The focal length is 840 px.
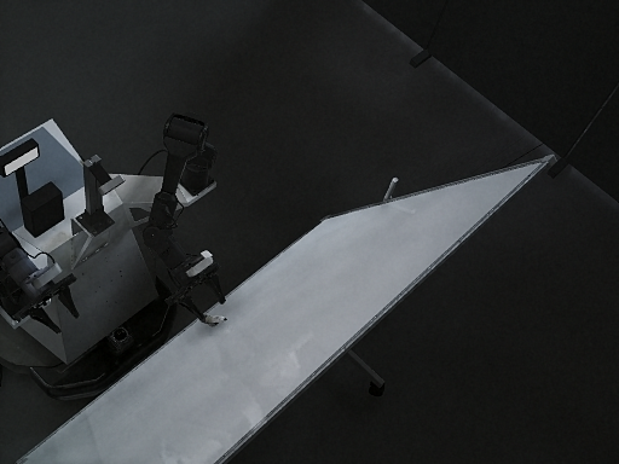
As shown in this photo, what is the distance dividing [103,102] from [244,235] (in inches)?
32.61

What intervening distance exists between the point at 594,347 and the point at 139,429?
6.942 ft

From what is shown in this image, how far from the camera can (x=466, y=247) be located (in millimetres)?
3373

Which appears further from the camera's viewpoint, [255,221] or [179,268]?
[255,221]

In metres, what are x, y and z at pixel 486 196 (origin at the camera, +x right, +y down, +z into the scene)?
(0.372, -0.075, 1.771)

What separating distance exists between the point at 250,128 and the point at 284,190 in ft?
1.079

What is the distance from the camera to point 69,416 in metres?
2.715

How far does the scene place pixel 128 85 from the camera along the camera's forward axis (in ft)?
11.462

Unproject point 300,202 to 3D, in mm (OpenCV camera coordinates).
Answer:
(-36, -117, 3338)

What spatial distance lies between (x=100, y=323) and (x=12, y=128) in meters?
1.056

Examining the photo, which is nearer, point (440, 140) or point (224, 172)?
point (224, 172)

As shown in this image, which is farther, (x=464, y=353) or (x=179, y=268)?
(x=464, y=353)

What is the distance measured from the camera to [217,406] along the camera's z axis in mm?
1535

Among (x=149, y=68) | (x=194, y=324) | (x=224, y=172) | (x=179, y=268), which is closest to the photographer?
(x=179, y=268)

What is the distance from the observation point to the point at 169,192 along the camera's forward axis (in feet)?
6.568

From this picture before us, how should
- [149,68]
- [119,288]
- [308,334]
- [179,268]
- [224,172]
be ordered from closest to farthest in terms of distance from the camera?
[308,334]
[179,268]
[119,288]
[224,172]
[149,68]

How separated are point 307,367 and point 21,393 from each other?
160.5cm

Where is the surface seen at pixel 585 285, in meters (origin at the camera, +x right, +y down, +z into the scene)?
(1.109, 0.216, 3.381)

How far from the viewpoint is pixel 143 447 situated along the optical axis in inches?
61.44

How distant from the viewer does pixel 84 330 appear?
2.595 m

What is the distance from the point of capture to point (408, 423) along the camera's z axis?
292.1 cm

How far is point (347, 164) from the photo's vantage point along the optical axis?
3.484 metres

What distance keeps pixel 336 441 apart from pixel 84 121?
5.247ft
